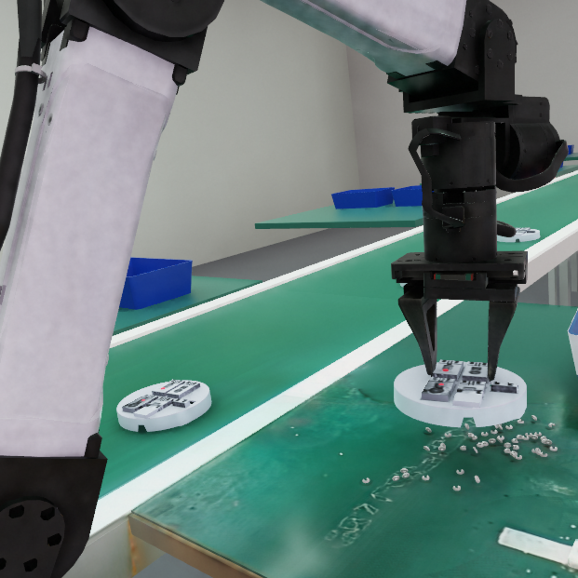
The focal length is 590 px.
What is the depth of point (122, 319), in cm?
111.7
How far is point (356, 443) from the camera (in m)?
0.544
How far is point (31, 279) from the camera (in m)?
0.265
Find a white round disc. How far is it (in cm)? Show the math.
Position in the image: (444, 393)
Edge pixels: (393, 393), (526, 393)
Apparent size = 526 - 393 = 133 px
Physical size ~ 10.2 cm
Distance = focal length * physical size / apparent size = 590 * 10.2 / 133 = 45.2 cm
